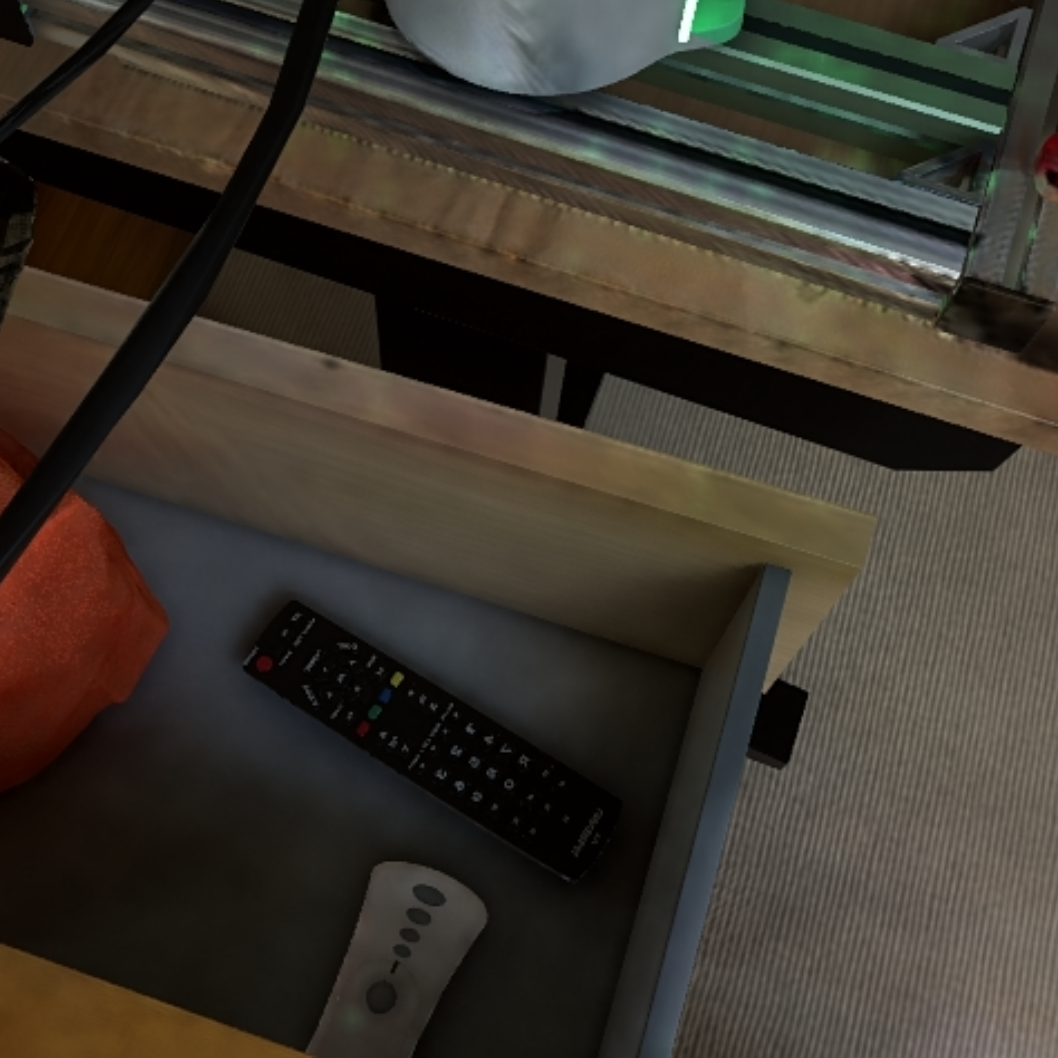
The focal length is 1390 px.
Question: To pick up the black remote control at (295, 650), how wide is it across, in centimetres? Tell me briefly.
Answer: Around 5.0 cm across.

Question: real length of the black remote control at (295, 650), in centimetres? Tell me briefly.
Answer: Looks like 20.8 cm.

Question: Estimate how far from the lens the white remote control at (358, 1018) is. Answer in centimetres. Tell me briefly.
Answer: Close to 64.9 cm.

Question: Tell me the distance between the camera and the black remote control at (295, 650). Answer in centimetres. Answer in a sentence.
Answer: It's about 73.4 cm away.

